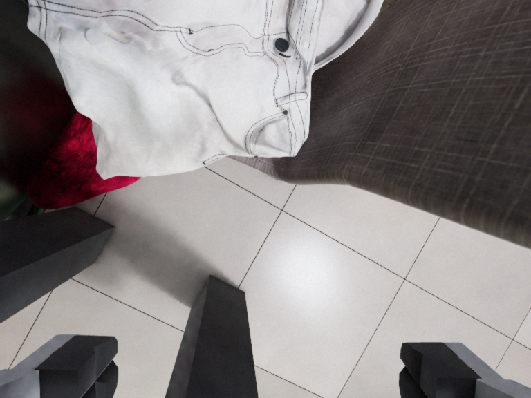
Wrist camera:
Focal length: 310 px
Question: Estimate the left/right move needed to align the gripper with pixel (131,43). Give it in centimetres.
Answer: My estimate is 12.7 cm left.

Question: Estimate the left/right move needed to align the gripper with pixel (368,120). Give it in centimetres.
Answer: My estimate is 14.3 cm right.

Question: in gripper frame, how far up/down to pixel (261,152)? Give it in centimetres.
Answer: You'd move 8.2 cm up.

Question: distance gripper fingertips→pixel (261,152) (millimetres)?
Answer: I estimate 353 mm.

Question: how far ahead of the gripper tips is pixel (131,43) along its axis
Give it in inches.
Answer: Pixel (131,43) is 8.7 in ahead.

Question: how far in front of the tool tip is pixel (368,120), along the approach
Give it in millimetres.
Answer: Roughly 347 mm ahead of the tips.

